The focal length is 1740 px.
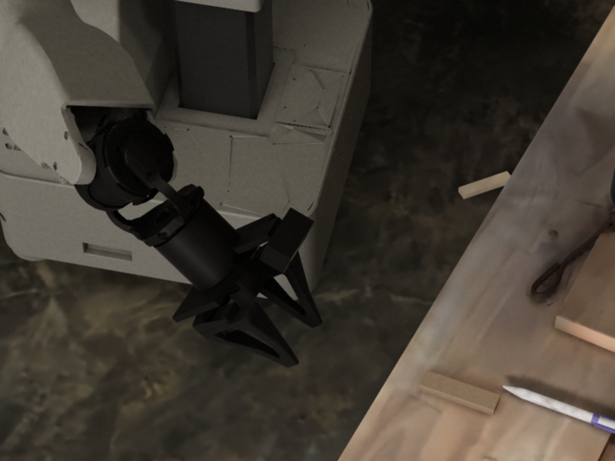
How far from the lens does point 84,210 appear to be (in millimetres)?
2555

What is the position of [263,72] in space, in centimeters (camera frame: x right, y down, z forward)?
(-6.6, -23.6, 259.4)

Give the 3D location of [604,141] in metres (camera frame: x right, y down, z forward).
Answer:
(0.296, -0.089, 1.729)

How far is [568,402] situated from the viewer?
153.5cm

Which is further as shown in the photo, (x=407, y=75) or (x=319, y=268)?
(x=407, y=75)

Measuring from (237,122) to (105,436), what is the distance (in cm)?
50.6

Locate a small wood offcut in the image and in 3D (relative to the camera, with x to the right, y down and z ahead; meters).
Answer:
(468, 189), at (0.260, -0.066, 2.812)

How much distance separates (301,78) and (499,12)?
22.85 inches

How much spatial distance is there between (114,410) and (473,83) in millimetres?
875

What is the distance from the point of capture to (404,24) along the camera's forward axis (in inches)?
120.87

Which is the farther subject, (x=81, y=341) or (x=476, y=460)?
(x=81, y=341)

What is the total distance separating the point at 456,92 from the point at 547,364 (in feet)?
4.762

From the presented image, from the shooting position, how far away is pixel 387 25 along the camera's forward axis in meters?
3.069

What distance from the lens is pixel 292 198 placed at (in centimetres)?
250.4

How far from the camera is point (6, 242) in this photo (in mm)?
2687

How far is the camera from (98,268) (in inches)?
104.69

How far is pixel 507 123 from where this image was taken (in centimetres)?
292.0

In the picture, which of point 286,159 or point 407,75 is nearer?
point 286,159

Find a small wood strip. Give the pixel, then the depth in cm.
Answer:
(480,400), 152.7 cm
